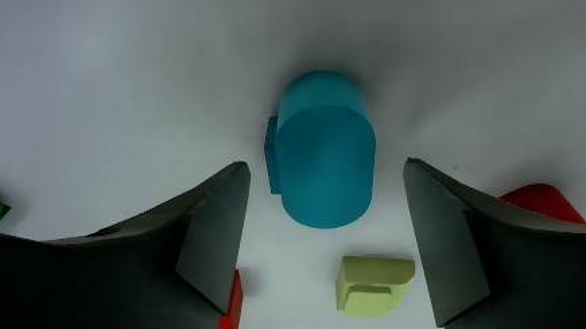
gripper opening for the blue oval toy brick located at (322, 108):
4.3 cm.
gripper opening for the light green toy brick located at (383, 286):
4.5 cm.
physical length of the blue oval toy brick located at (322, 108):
7.0 cm.
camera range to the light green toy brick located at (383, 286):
20.6 cm.
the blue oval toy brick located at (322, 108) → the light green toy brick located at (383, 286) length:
13.5 cm.
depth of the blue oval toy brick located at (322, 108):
11.9 cm.
